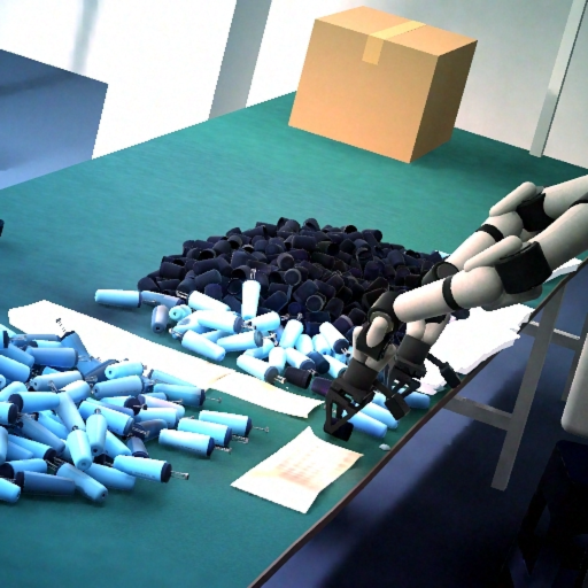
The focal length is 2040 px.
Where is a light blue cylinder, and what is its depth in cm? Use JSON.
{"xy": [169, 435], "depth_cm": 353.1}
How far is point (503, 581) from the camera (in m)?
5.294
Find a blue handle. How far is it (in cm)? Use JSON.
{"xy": [121, 384], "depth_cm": 362.4}
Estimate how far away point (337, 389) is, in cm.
371.5
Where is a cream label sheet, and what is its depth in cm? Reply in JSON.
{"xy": [286, 478], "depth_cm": 352.5}
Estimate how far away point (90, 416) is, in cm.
339.3
